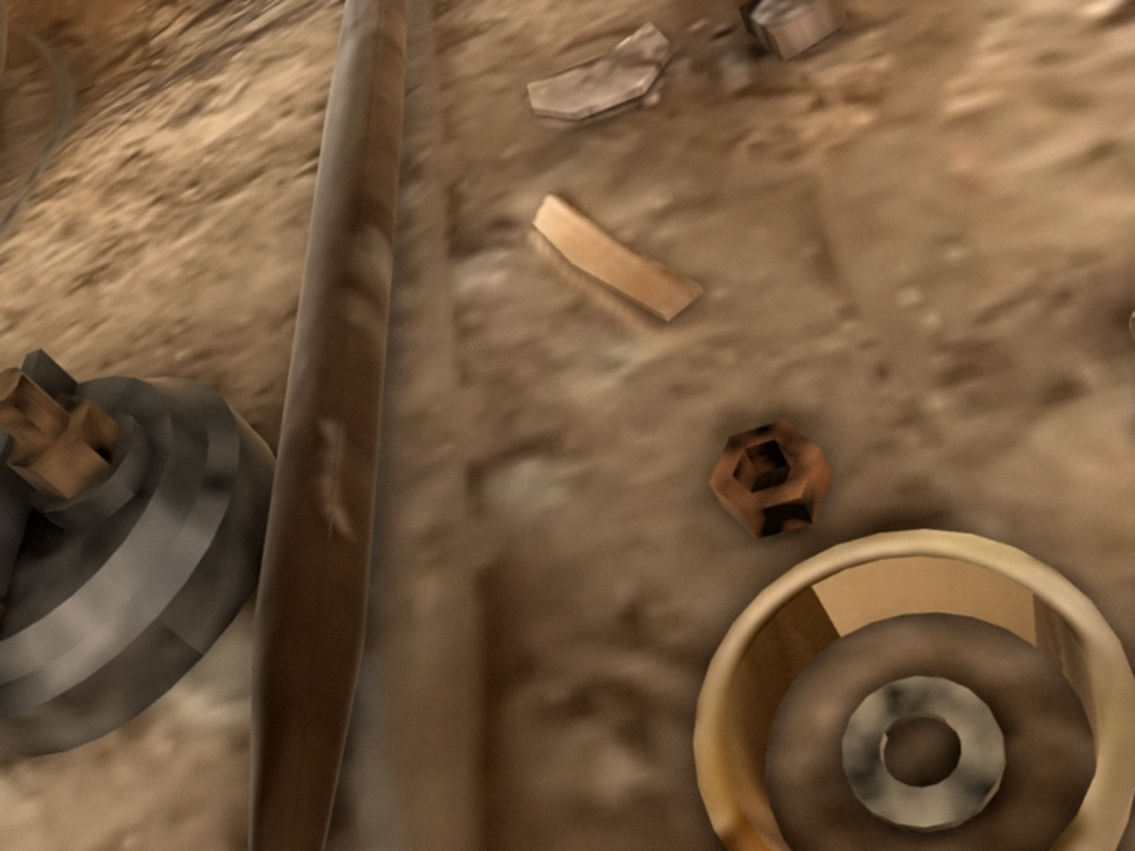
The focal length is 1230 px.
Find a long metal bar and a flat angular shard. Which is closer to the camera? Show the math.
Long metal bar: pixel (327, 378), depth ~ 19.0 cm
Flat angular shard: pixel (637, 68), depth ~ 23.7 cm
Depths: 19.0 < 23.7
Closer: long metal bar
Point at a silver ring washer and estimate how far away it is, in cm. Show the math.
Pixel: (906, 804)
Edges: (852, 790), (994, 718)
Size in pixels = sqrt((994 - 852)**2 + (790 - 718)**2) = 159 px
Real size ~ 1.7 cm
Depth = focal length * real size / size in pixels = 1230 * 1.7 / 159 = 13.2 cm
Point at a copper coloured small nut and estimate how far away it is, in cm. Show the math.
Pixel: (742, 471)
Edges: (717, 496), (826, 462)
Size in pixels = sqrt((826 - 717)**2 + (496 - 462)**2) = 114 px
Real size ~ 1.5 cm
Depth = focal length * real size / size in pixels = 1230 * 1.5 / 114 = 16.2 cm
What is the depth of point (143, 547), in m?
0.176
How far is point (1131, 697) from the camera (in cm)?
11.8
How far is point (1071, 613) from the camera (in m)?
0.125
